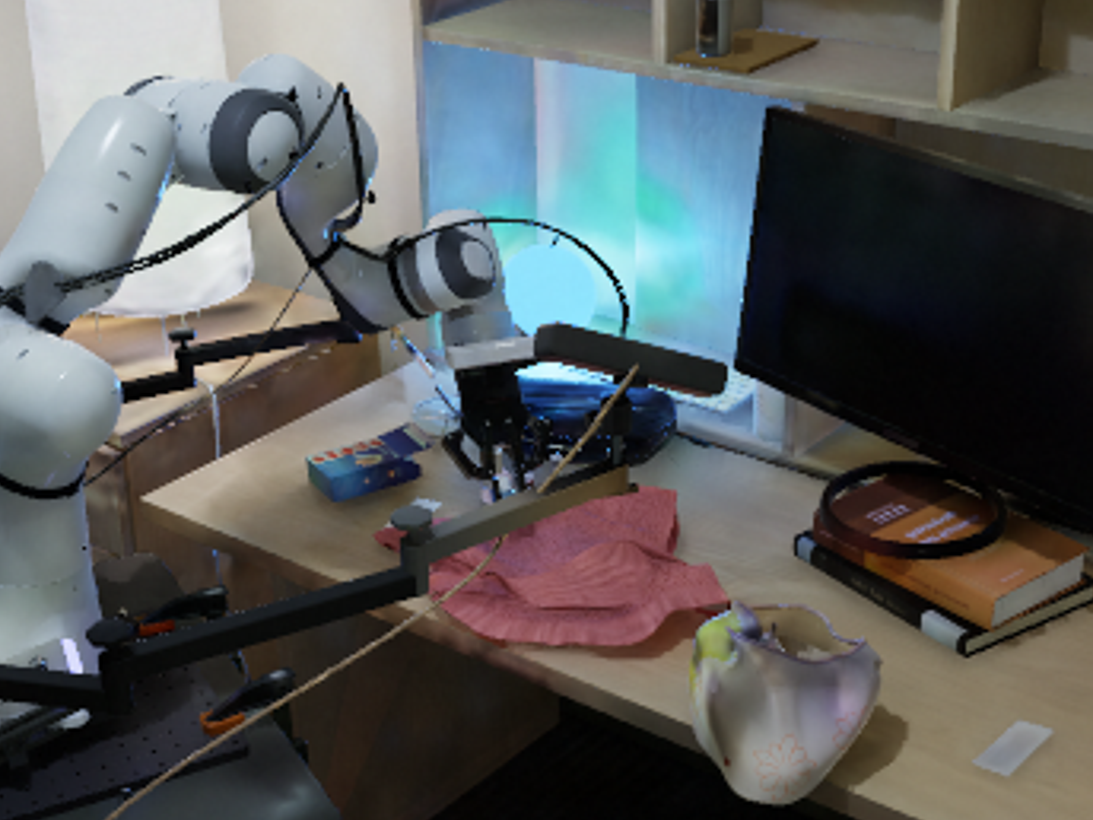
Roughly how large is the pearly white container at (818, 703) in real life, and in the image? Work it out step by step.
True size ≈ 17.6 cm
Edge pixels: (693, 648), (848, 747)
Size in the image = √((848 - 693)² + (747 - 648)²) = 184 px
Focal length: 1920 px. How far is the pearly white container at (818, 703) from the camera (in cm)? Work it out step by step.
Depth = focal length · true size / size in the image = 1920 · 17.6 / 184 = 183.7 cm
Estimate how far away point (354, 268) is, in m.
2.22
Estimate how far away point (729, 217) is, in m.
2.65
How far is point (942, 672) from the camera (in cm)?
199.4
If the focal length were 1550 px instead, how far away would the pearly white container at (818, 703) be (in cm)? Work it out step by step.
Depth = focal length · true size / size in the image = 1550 · 17.6 / 184 = 148.3 cm
